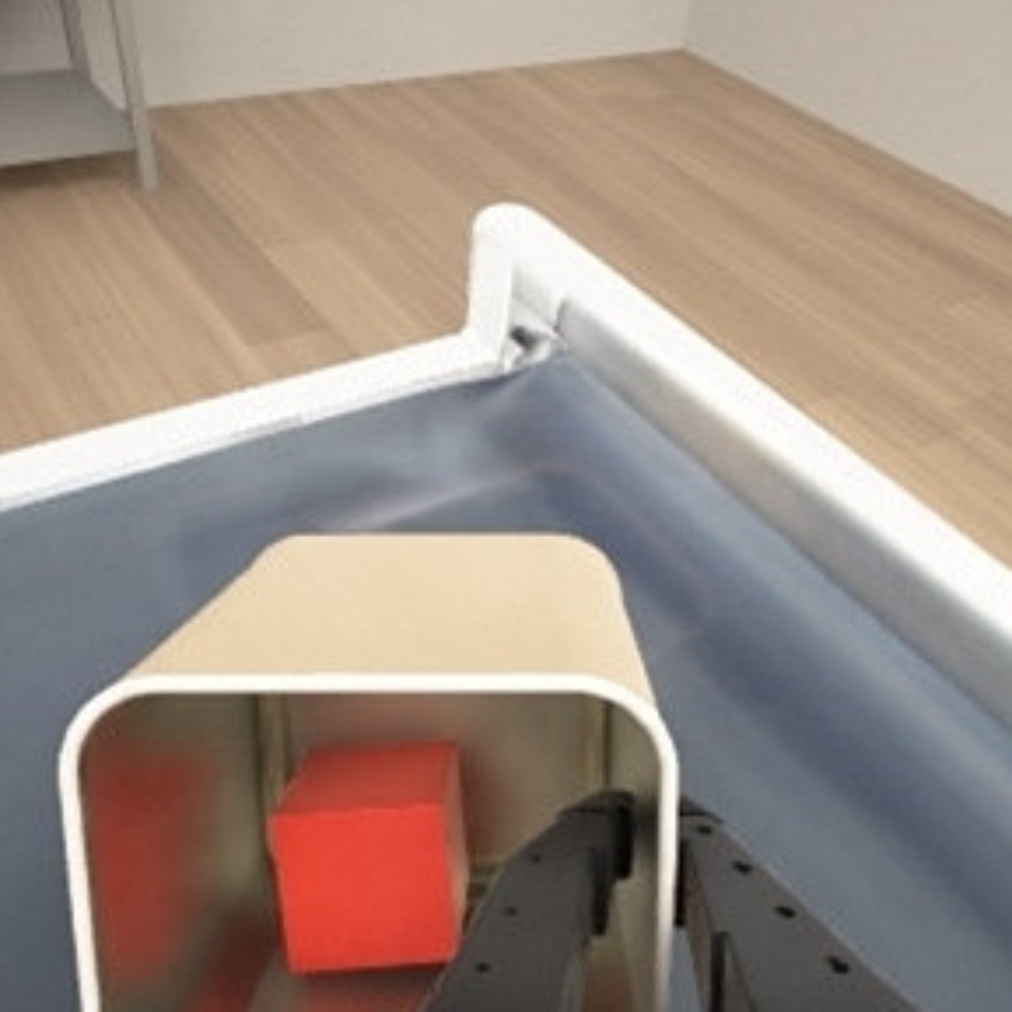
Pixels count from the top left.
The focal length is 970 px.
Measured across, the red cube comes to 3.5 cm.
